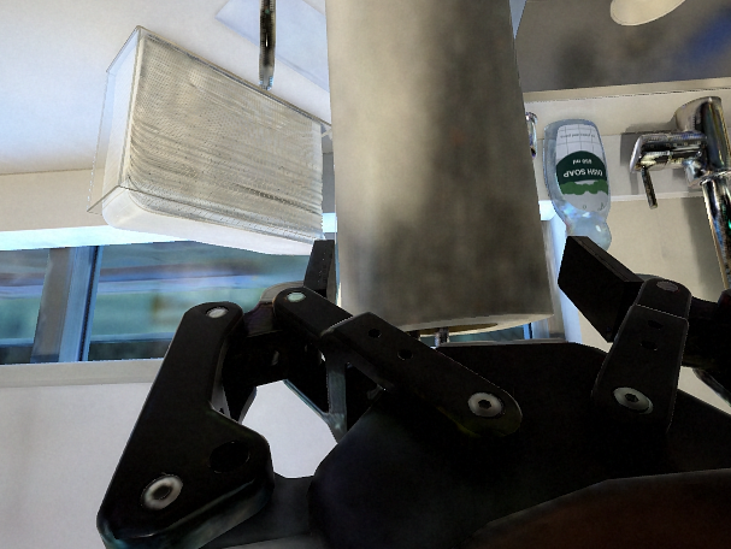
Report the depth value at the chrome tap spout seen at [730, 228].
Answer:
In this image, the depth of the chrome tap spout seen at [730, 228] is roughly 51 centimetres.
how much further back is the spot at pixel [571, 84] compared to the spot at pixel [263, 84]
Answer:
The extra depth of the spot at pixel [571, 84] over the spot at pixel [263, 84] is 36 centimetres.
Estimate depth: the spot at pixel [447, 34].
Answer:
The range from the camera to the spot at pixel [447, 34] is 16 centimetres.
